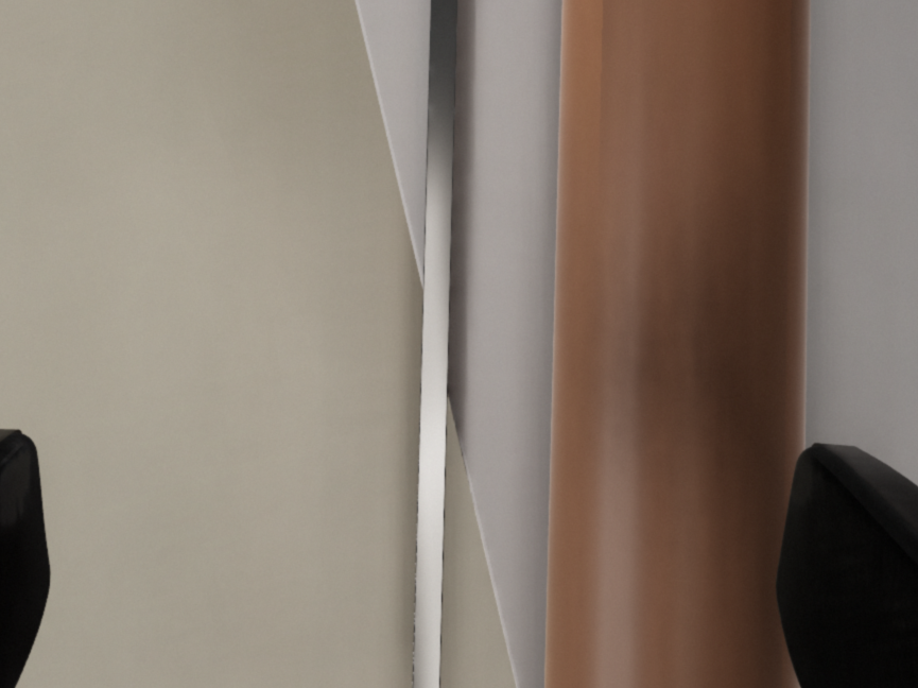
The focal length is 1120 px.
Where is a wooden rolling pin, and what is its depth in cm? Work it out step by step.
Pixel: (708, 497)
Opposite edges: (555, 263), (807, 266)
Span in pixels = √((807 - 555)² + (266 - 263)²) = 252 px
Real span ≈ 3.9 cm
Depth = focal length · real span / span in pixels = 1120 · 3.9 / 252 = 17.3 cm
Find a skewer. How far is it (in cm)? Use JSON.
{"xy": [438, 134], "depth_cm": 20.6}
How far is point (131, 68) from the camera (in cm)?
22.5
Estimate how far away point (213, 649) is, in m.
0.218
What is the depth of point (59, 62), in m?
0.225
